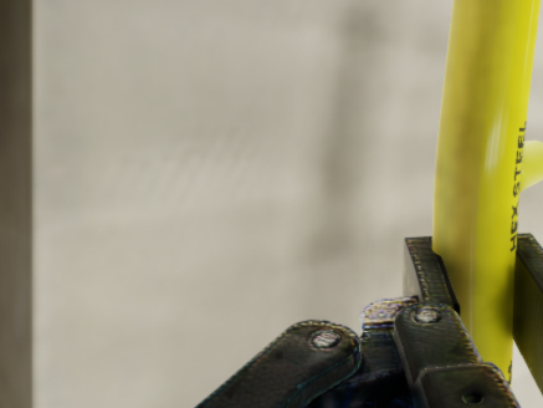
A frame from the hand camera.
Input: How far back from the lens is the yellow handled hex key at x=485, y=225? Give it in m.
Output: 0.142
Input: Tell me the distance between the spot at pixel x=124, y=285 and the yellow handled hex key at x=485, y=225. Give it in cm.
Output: 7.4
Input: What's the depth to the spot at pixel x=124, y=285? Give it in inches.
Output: 5.6
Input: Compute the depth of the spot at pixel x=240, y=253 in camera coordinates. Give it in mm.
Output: 161
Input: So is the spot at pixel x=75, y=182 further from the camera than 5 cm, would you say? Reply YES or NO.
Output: YES.
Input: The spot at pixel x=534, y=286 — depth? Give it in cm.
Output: 13.8
